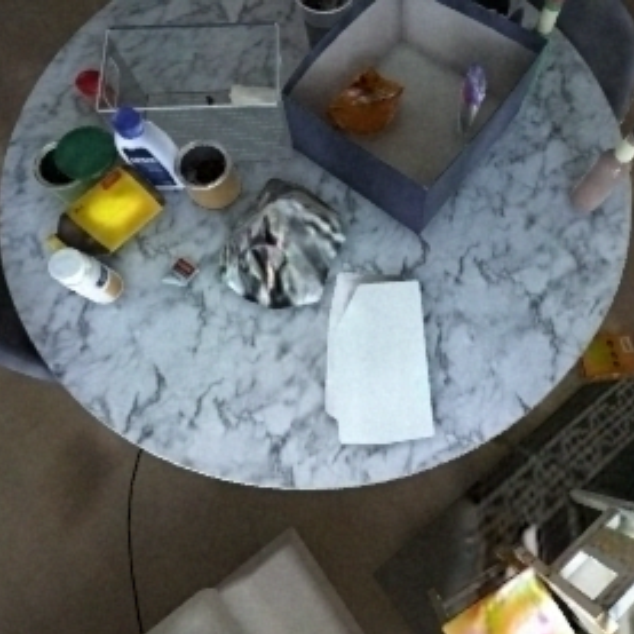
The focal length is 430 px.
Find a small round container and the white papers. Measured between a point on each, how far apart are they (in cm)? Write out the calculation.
Small round container: pixel (209, 193), depth ≈ 65.1 cm
White papers: pixel (367, 342), depth ≈ 63.6 cm
Gap in the image plane ≈ 32.8 cm
Depth gap = 65.1 - 63.6 = 1.5 cm
Total distance = √(gap in the image plane² + depth gap²) = √(32.8² + 1.5²) = 32.8 cm
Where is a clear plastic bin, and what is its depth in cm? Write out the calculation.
Position in the image: (252, 56)
Opposite edges: (191, 23), (194, 139)
Span in pixels = √((194 - 191)² + (139 - 23)²) = 116 px
Actual span ≈ 16.7 cm
Depth = focal length × actual span / span in pixels = 430 × 16.7 / 116 = 61.9 cm
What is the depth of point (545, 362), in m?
0.644
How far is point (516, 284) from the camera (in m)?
0.675
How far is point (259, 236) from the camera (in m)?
0.642
